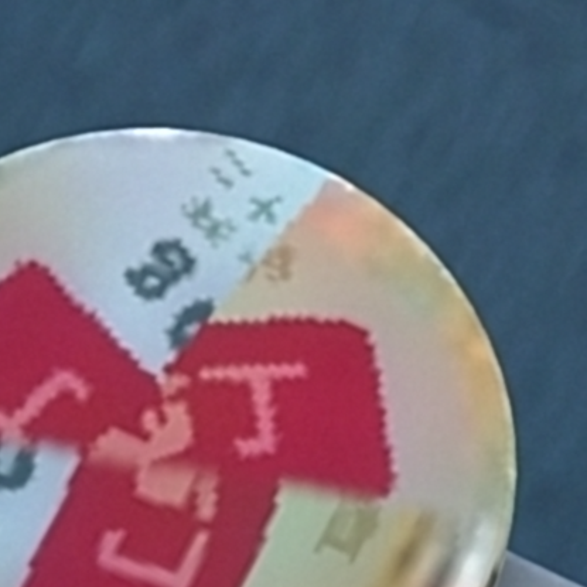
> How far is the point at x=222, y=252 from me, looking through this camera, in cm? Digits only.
52.6
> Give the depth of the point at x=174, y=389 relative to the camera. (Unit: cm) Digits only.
51.9
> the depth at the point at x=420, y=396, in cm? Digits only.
51.9
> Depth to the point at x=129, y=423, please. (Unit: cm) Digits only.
51.7
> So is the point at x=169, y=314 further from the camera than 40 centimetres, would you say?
yes
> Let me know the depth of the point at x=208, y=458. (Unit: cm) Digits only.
51.6
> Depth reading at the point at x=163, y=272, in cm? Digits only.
52.5
